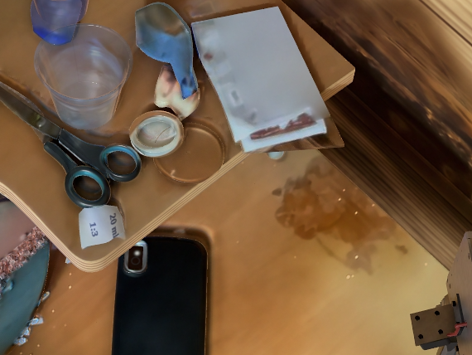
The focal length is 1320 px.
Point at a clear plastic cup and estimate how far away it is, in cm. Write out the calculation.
Pixel: (101, 64)
Edge pixels: (64, 25), (112, 116)
Size in the image = √((112 − 64)² + (116 − 25)²) = 103 px
Real size ≈ 8.4 cm
Distance from the camera = focal length × real size / size in the image = 1320 × 8.4 / 103 = 107.7 cm
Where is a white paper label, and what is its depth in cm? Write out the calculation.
Pixel: (93, 230)
Edge pixels: (79, 228), (122, 220)
Size in the image = √((122 − 79)² + (228 − 220)²) = 44 px
Real size ≈ 3.5 cm
Distance from the camera = focal length × real size / size in the image = 1320 × 3.5 / 44 = 105.0 cm
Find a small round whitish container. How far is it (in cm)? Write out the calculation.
Pixel: (148, 127)
Edge pixels: (129, 133), (183, 133)
Size in the image = 183 − 129 = 54 px
Real size ≈ 4.5 cm
Distance from the camera = focal length × real size / size in the image = 1320 × 4.5 / 54 = 110.0 cm
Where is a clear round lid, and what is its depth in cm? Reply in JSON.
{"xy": [192, 165], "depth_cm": 109.2}
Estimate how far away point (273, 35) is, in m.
1.17
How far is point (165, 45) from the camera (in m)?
1.14
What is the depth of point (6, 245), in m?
1.10
